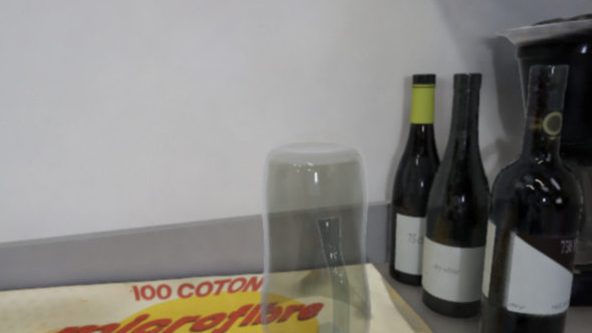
In this image, the depth of pixel (148, 310) is roughly 53.5 centimetres.
The depth of the wine bottle located at (543, 232) is 35.4 centimetres.
The large transparent container located at (302, 246) lies at a distance from the wine bottle located at (543, 232) of about 21.6 centimetres.
From where the picture was taken, the large transparent container located at (302, 246) is about 42.3 centimetres away.
